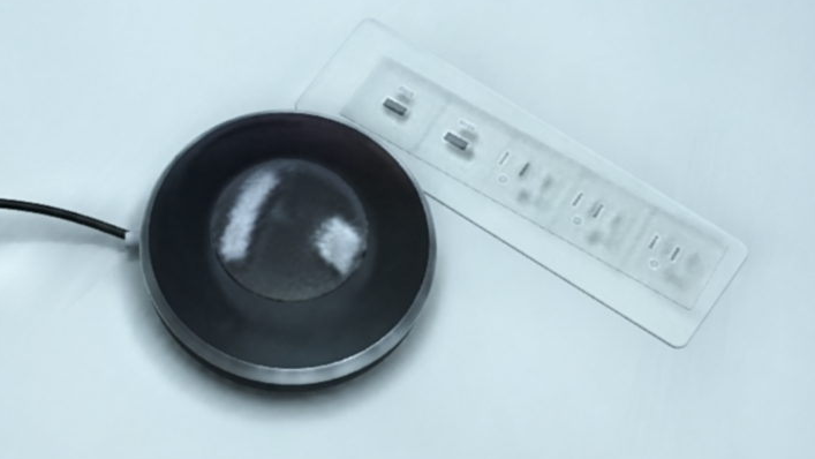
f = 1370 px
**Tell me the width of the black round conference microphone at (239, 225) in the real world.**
Approximately 13.6 cm

